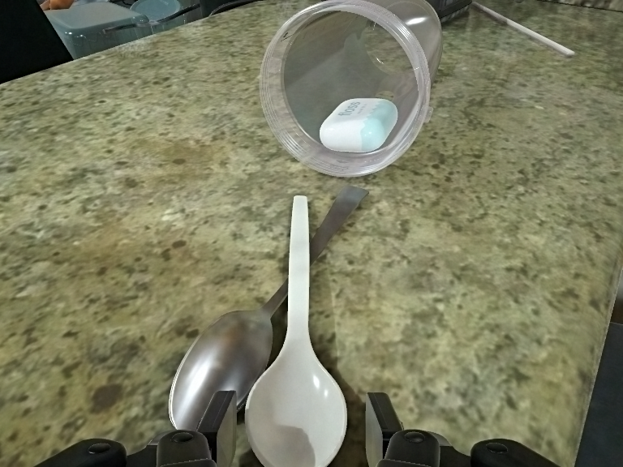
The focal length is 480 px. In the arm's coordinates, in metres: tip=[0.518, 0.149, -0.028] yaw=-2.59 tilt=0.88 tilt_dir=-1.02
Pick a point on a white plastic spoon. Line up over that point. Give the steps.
White plastic spoon: at (293, 416)
Spot straight below the gripper: (301, 431)
Gap right in the image ≈ -0.003 m
Gap up in the image ≈ 0.007 m
Image right, in the arm's axes = (cos(yaw), sin(yaw)) = (cos(-2.59), sin(-2.59)) = (-0.852, -0.524)
Image up, in the arm's axes = (-sin(yaw), cos(yaw)) = (0.524, -0.852)
Move = gap right × image right + gap up × image up = -0.003 × (-0.852, -0.524) + 0.007 × (0.524, -0.852) = (0.006, -0.004) m
Target = tip + move = (0.518, 0.149) + (0.006, -0.004) = (0.524, 0.145) m
Length of the move = √(0.006² + (-0.004)²) = 0.007 m
Lined up to begin with (within 0.02 m)? 0.007 < 0.02, so yes
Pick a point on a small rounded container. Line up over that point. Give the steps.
Small rounded container: at (365, 126)
Spot straight below the gripper: (301, 431)
Gap right in the image ≈ 0.036 m
Gap up in the image ≈ 0.187 m
Image right, in the arm's axes = (cos(yaw), sin(yaw)) = (cos(-2.59), sin(-2.59)) = (-0.852, -0.524)
Image up, in the arm's axes = (-sin(yaw), cos(yaw)) = (0.524, -0.852)
Move = gap right × image right + gap up × image up = 0.036 × (-0.852, -0.524) + 0.187 × (0.524, -0.852) = (0.067, -0.178) m
Target = tip + move = (0.518, 0.149) + (0.067, -0.178) = (0.585, -0.029) m
Length of the move = √(0.067² + (-0.178)²) = 0.190 m
Lined up to begin with (within 0.02 m)? 0.190 ≥ 0.02, so no
